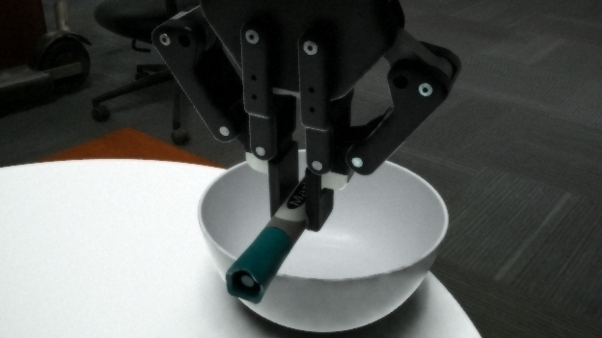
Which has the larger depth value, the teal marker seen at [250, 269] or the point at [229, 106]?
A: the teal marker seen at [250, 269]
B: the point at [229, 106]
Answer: B
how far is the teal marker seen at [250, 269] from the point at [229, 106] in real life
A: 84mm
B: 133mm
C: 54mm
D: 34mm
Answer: A
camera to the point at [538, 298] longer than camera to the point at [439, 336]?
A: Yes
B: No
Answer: A
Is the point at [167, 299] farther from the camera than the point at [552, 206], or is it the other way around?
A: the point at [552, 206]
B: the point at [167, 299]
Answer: A
